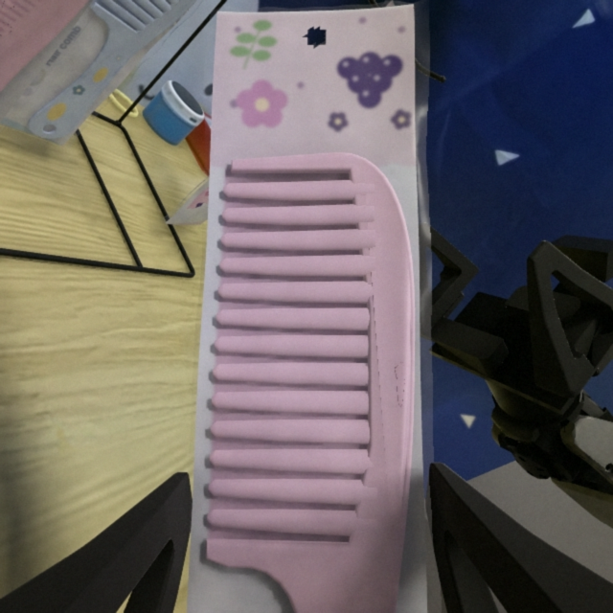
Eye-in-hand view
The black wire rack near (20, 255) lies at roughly 27.7 cm from the camera.
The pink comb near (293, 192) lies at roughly 11.4 cm from the camera.
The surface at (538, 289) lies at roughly 20.7 cm from the camera.
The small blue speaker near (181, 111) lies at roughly 53.5 cm from the camera.
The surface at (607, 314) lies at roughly 22.8 cm from the camera.
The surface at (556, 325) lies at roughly 21.3 cm from the camera.
